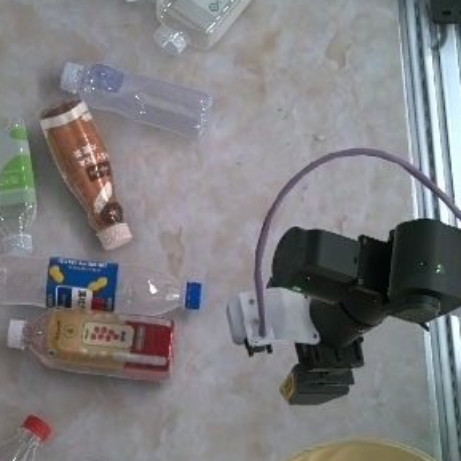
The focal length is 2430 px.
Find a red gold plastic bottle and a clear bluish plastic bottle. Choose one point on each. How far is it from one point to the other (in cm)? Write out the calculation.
Red gold plastic bottle: at (107, 332), depth: about 264.1 cm
Clear bluish plastic bottle: at (189, 115), depth: about 274.5 cm
Gap across the image: about 25.7 cm
Depth gap = 274.5 - 264.1 = 10.4 cm
Total distance = sqrt(gap across the image^2 + depth gap^2) = sqrt(25.7^2 + 10.4^2) = 27.7 cm
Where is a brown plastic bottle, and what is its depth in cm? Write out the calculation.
Location: (93, 181)
Edges: (58, 102), (111, 229)
Span in the image = sqrt((111 - 58)^2 + (229 - 102)^2) = 138 px
Actual span: about 15.7 cm
Depth = focal length * actual span / span in the image = 2430 * 15.7 / 138 = 276.5 cm
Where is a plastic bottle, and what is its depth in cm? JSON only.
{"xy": [114, 291], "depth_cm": 266.5}
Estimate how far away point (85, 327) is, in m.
2.646
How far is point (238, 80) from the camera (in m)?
2.815
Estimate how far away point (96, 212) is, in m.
2.718
